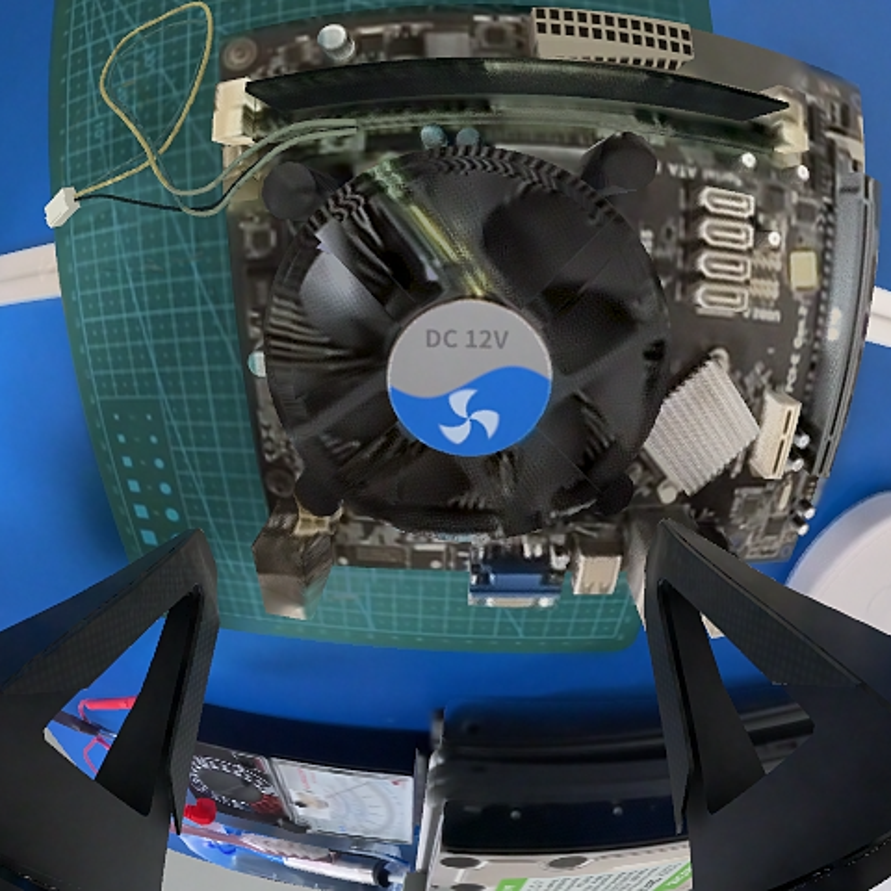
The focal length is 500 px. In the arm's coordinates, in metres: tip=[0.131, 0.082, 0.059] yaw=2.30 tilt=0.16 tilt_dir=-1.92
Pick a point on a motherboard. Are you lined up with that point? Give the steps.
Motherboard: at (444, 362)
Where the gripper would land: (435, 488)
Error right in the picture ≈ 0.003 m
Error up in the picture ≈ 0.038 m
Picture right, in the arm's axes = (cos(yaw), sin(yaw)) = (cos(2.30), sin(2.30)) = (-0.666, 0.746)
Picture up, in the arm's axes = (-sin(yaw), cos(yaw)) = (-0.746, -0.666)
Move = error right × picture right + error up × picture up = 0.003 × (-0.666, 0.746) + 0.038 × (-0.746, -0.666) = (-0.030, -0.023) m
Target = tip + move = (0.131, 0.082) + (-0.030, -0.023) = (0.101, 0.059) m
Length of the move = √((-0.030)² + (-0.023)²) = 0.038 m
Lined up (within 0.02 m)? 0.038 ≥ 0.02, so no
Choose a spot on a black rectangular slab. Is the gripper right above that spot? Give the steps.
Black rectangular slab: at (490, 717)
Where the gripper would land: (435, 488)
Error right in the picture ≈ 0.022 m
Error up in the picture ≈ -0.128 m
Picture right, in the arm's axes = (cos(yaw), sin(yaw)) = (cos(2.30), sin(2.30)) = (-0.666, 0.746)
Picture up, in the arm's axes = (-sin(yaw), cos(yaw)) = (-0.746, -0.666)
Move = error right × picture right + error up × picture up = 0.022 × (-0.666, 0.746) + (-0.128) × (-0.746, -0.666) = (0.081, 0.102) m
Target = tip + move = (0.131, 0.082) + (0.081, 0.102) = (0.212, 0.184) m
Length of the move = √(0.081² + 0.102²) = 0.130 m
Lined up (within 0.02 m)? 0.130 ≥ 0.02, so no
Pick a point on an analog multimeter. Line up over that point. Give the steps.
Analog multimeter: at (303, 787)
Where the gripper would land: (435, 488)
Error right in the picture ≈ -0.071 m
Error up in the picture ≈ -0.193 m
Picture right, in the arm's axes = (cos(yaw), sin(yaw)) = (cos(2.30), sin(2.30)) = (-0.666, 0.746)
Picture up, in the arm's axes = (-sin(yaw), cos(yaw)) = (-0.746, -0.666)
Move = error right × picture right + error up × picture up = -0.071 × (-0.666, 0.746) + (-0.193) × (-0.746, -0.666) = (0.191, 0.076) m
Target = tip + move = (0.131, 0.082) + (0.191, 0.076) = (0.322, 0.158) m
Length of the move = √(0.191² + 0.076²) = 0.206 m
Lined up before moving (within 0.02 m)? 0.206 ≥ 0.02, so no
